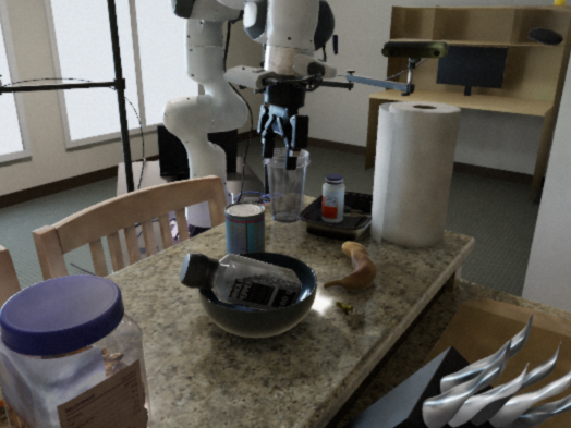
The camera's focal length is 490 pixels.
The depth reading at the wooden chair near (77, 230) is 97.6 cm.
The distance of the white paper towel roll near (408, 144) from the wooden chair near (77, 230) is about 66.8 cm.
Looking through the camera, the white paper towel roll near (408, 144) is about 95.5 cm away.
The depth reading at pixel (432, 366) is 54.7 cm.
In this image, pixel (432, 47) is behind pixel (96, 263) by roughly 25.2 cm.
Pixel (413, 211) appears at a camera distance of 99.7 cm.
